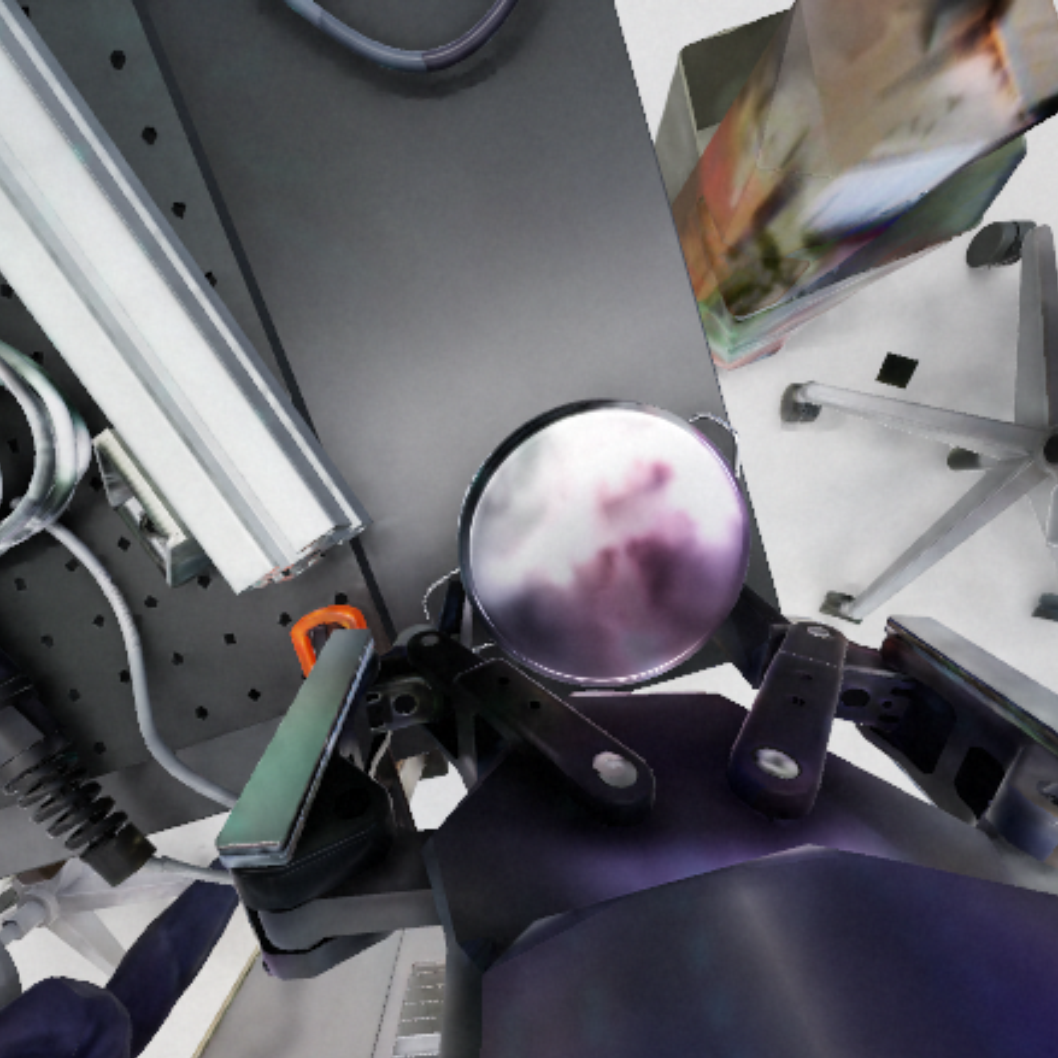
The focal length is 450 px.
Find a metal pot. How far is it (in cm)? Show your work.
Pixel: (622, 545)
Edges: (467, 491), (743, 583)
Size in pixels = √((743 − 467)² + (583 − 491)²) = 291 px
Physical size ≈ 8.3 cm
Depth = focal length × physical size / size in pixels = 450 × 8.3 / 291 = 12.8 cm
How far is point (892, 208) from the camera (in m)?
0.450
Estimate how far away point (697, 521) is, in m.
0.126
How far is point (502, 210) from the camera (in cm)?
16.8
